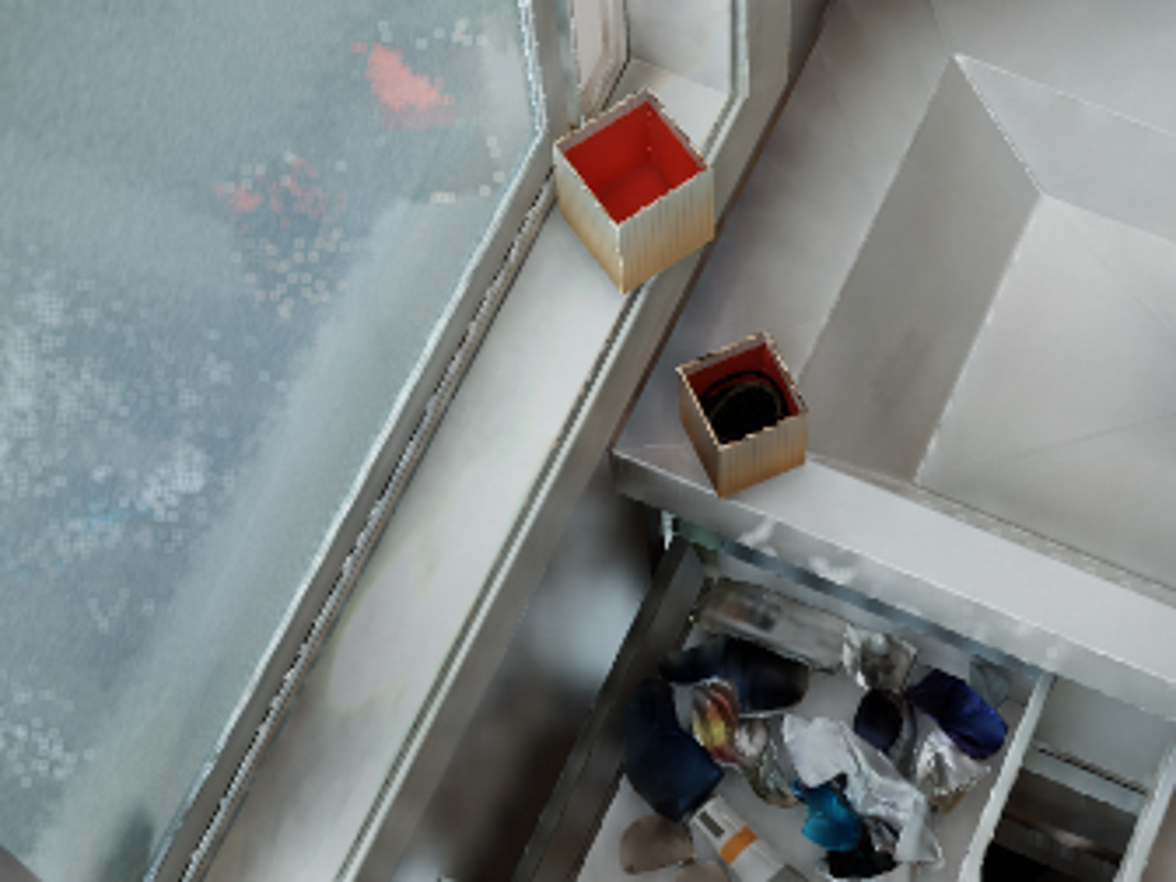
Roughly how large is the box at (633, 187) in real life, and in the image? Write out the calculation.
Real span ≈ 10.3 cm
Edges: (591, 121), (679, 258)
Span in pixels = sqrt((679 - 591)^2 + (258 - 121)^2) = 163 px
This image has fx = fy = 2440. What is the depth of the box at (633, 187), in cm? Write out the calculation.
Depth = focal length * real span / span in pixels = 2440 * 10.3 / 163 = 154.2 cm
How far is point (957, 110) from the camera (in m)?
1.751
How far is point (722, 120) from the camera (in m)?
1.586
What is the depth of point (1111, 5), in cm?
175.1
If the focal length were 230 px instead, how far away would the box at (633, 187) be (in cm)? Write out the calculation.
Depth = focal length * real span / span in pixels = 230 * 10.3 / 163 = 14.5 cm
